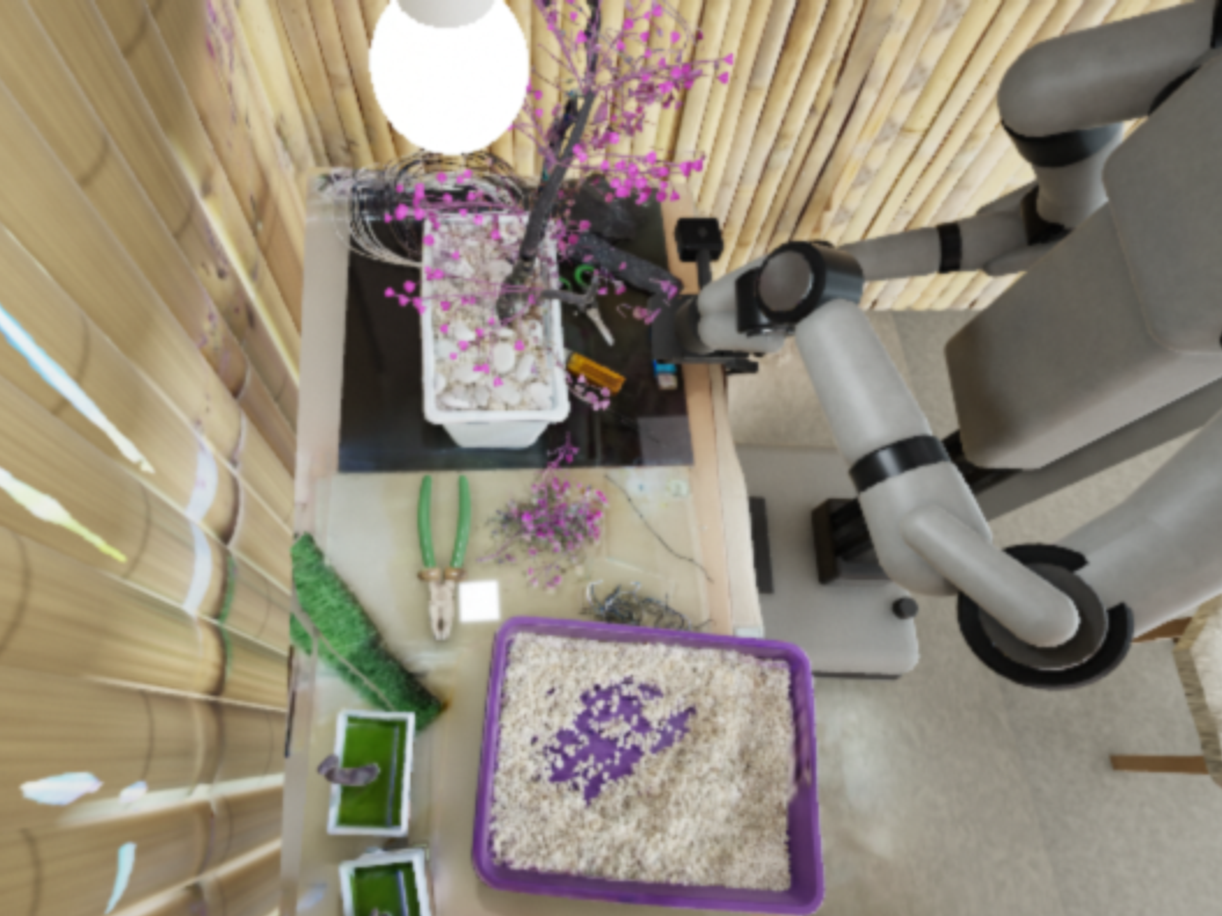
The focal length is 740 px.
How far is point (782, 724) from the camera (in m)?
0.741
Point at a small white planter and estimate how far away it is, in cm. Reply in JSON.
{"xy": [369, 745], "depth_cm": 70.7}
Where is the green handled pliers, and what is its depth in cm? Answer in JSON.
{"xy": [439, 604], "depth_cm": 77.9}
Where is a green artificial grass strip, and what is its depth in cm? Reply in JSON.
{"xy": [332, 599], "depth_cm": 78.1}
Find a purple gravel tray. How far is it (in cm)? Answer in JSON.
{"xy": [599, 766], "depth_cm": 73.2}
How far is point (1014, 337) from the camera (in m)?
0.765
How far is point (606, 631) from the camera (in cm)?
74.5
